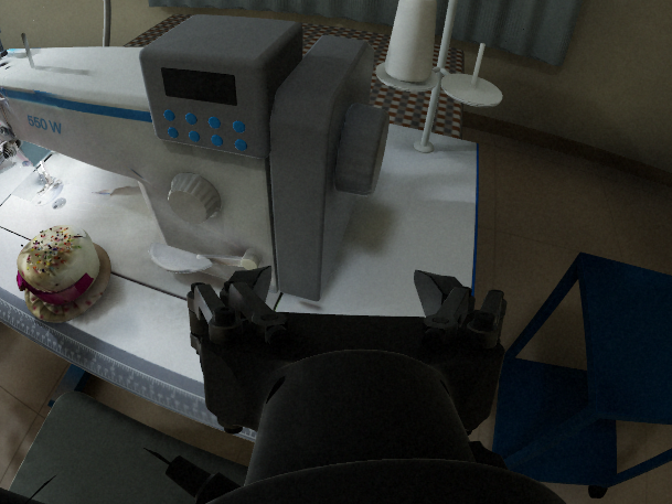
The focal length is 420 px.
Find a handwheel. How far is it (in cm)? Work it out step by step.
Position in the image: (369, 153)
Edge pixels: (351, 193), (369, 106)
Apparent size = √((369 − 351)² + (193 − 106)²) = 89 px
True size ≈ 7.3 cm
Depth = focal length × true size ÷ apparent size = 420 × 7.3 ÷ 89 = 34.4 cm
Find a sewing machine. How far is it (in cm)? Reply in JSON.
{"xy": [177, 90], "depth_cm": 28.1}
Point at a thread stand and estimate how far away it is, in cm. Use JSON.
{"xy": [461, 86], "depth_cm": 50.0}
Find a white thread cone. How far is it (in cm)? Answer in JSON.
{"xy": [419, 40], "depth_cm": 45.1}
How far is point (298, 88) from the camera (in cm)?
29.0
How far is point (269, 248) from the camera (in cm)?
39.8
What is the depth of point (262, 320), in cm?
12.1
